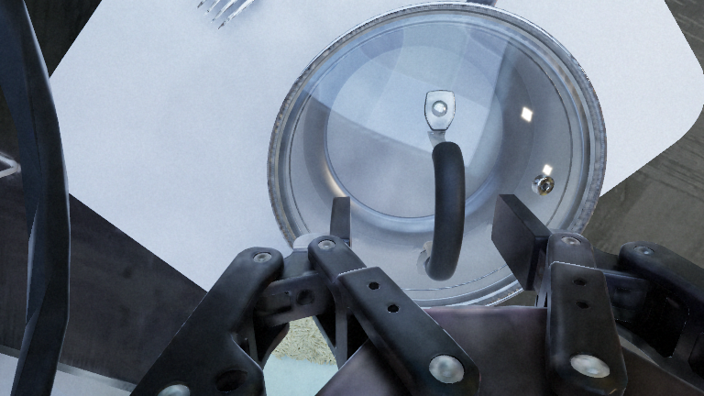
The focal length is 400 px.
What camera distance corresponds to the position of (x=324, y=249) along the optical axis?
0.388 feet

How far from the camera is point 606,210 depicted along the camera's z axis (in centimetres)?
100.5

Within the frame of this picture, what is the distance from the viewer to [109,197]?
334 mm

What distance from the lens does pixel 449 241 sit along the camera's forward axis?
0.532ft

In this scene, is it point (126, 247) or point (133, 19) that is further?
point (126, 247)

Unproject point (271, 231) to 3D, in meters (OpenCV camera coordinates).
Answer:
(-0.068, 0.028, 0.341)

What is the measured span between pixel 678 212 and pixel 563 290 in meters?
1.19

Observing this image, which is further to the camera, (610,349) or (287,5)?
(287,5)

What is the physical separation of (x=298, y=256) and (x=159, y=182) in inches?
9.72

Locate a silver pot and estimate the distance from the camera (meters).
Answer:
(440, 5), 0.178 meters

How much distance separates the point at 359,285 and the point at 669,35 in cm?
30.5

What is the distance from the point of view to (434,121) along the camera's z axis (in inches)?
7.36

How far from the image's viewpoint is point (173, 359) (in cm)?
8.0

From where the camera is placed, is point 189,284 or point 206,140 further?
point 189,284

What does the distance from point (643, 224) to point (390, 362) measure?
1.19 meters

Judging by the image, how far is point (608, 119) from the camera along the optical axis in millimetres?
294

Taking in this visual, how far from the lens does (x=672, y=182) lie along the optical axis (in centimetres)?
97.1

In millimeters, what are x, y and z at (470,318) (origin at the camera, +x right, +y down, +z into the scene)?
(28, 28, 94)
